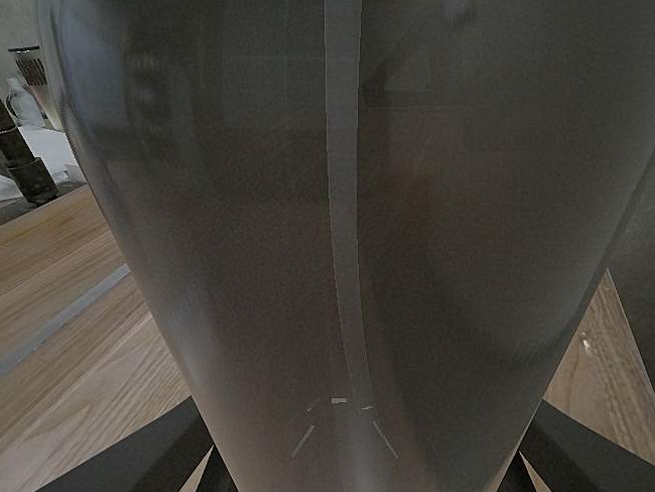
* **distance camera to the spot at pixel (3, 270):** 418 millimeters
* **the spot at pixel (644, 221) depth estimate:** 762 millimeters
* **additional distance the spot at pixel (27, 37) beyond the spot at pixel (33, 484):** 935 millimeters
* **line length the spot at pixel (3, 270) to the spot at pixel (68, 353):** 196 millimeters
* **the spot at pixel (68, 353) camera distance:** 308 millimeters
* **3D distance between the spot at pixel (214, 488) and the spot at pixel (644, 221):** 991 millimeters
